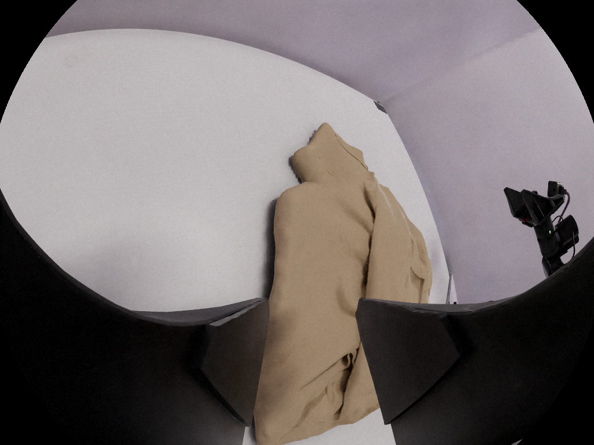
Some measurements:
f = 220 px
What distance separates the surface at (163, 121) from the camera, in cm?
Depth: 13.3 cm.

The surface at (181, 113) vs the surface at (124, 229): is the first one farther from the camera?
yes

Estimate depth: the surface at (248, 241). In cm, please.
Around 15.9 cm.

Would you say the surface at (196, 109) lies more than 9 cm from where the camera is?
yes

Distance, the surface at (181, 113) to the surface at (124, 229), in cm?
It's about 10.5 cm.

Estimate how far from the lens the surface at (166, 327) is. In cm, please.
Close to 2.3 cm.

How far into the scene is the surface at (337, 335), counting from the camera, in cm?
It's 15.8 cm away.

